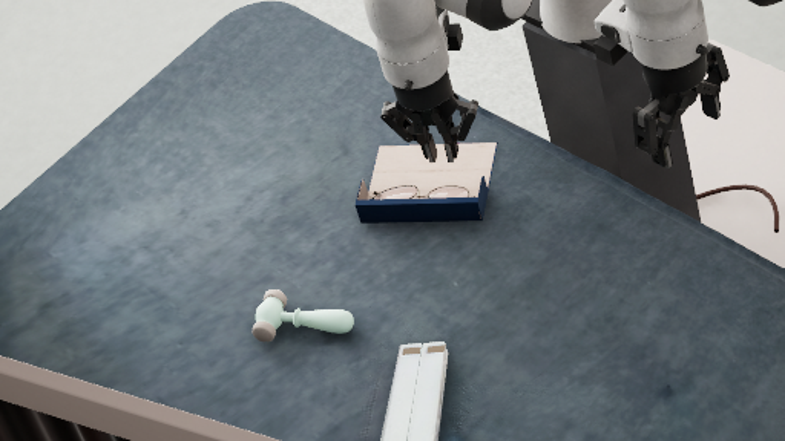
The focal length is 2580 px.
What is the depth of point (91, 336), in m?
3.471
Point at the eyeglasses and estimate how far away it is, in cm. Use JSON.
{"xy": [411, 190], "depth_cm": 349.5}
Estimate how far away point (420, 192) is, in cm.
351.7
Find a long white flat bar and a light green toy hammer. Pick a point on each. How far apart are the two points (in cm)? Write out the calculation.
Long white flat bar: pixel (411, 398), depth ≈ 324.7 cm
Light green toy hammer: pixel (267, 329), depth ≈ 336.8 cm
Offset across the image ≈ 20.4 cm
Depth offset = 336.8 - 324.7 = 12.1 cm
Straight-line distance = sqrt(offset across the image^2 + depth offset^2) = sqrt(20.4^2 + 12.1^2) = 23.7 cm
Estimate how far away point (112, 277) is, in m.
3.537
